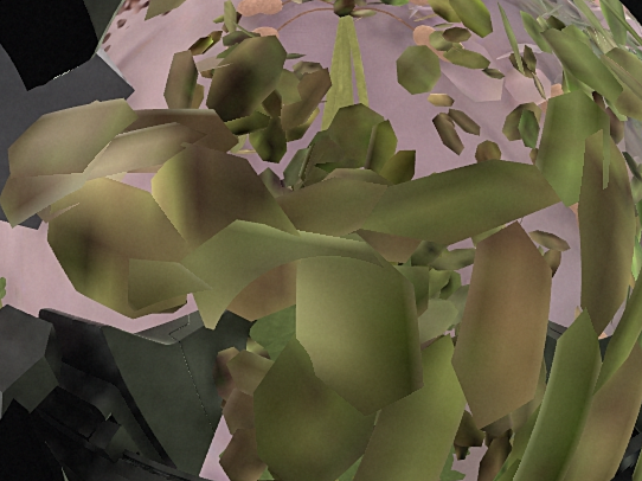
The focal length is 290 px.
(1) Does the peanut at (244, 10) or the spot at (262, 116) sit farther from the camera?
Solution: The peanut at (244, 10)
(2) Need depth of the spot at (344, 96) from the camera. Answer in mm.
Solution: 123 millimeters
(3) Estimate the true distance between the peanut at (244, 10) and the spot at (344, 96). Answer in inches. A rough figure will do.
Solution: 4 inches
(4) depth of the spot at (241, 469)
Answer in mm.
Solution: 45 millimeters
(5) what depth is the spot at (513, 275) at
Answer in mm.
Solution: 20 millimeters
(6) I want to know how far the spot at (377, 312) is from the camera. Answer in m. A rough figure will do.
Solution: 0.02 meters
